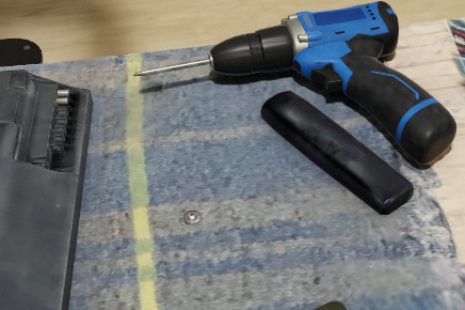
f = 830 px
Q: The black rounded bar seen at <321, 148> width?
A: around 45 millimetres
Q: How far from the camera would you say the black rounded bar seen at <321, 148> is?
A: around 766 millimetres
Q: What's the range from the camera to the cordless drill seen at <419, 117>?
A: around 747 millimetres
